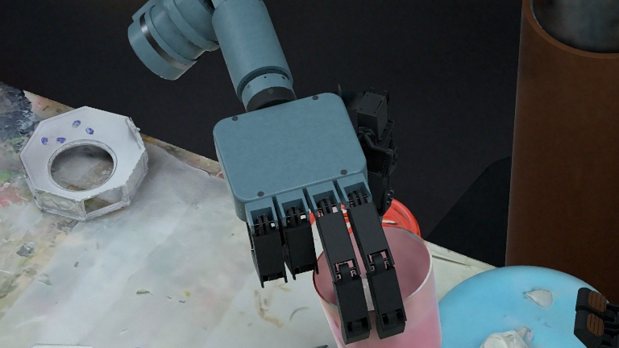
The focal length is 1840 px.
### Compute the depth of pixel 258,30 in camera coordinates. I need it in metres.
Maybe 1.53 m.

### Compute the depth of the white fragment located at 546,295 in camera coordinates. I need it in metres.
Maybe 1.70 m.

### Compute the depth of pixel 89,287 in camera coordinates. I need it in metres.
Maybe 1.76 m.

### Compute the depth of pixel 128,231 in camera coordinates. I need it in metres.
Maybe 1.81 m.

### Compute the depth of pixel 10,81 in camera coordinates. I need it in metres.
Maybe 2.99 m.

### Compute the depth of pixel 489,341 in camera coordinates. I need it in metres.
Maybe 1.65 m.

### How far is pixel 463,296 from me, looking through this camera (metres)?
Maybe 1.71 m.

